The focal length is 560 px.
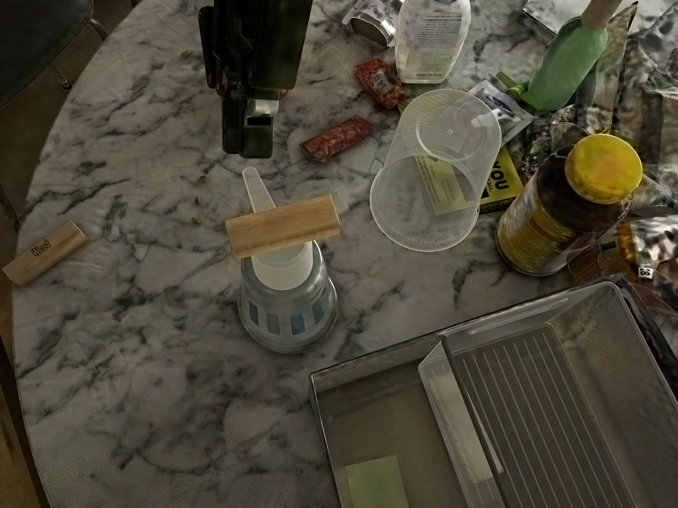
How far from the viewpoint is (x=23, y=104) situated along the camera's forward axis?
1.47 m

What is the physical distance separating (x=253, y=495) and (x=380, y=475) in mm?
112

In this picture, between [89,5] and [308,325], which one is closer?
[308,325]

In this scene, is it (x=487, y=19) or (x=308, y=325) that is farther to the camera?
(x=487, y=19)

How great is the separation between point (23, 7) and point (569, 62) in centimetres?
96.8

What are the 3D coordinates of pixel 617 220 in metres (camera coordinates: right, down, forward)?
(0.226, -0.027, 0.452)

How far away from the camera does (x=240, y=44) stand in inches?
13.28

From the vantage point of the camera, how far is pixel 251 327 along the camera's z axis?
514 millimetres

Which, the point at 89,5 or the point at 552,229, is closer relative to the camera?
the point at 552,229

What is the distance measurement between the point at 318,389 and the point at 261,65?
291 millimetres

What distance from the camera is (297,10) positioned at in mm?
308

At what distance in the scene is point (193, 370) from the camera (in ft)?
1.70

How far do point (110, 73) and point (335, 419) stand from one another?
0.46m

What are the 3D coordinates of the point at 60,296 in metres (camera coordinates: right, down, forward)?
(-0.269, 0.041, 0.537)

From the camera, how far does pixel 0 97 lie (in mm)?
958

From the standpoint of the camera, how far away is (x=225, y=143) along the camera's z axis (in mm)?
387

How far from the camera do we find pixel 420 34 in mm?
570

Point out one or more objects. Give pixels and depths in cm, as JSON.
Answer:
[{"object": "wooden block", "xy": [41, 263], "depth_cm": 53.1}, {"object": "yellow lidded jar", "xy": [546, 210], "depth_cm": 46.2}, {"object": "translucent plastic container", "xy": [458, 162], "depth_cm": 45.0}, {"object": "white bottle", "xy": [434, 37], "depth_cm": 57.4}, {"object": "green bottle", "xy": [583, 50], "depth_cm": 55.0}]
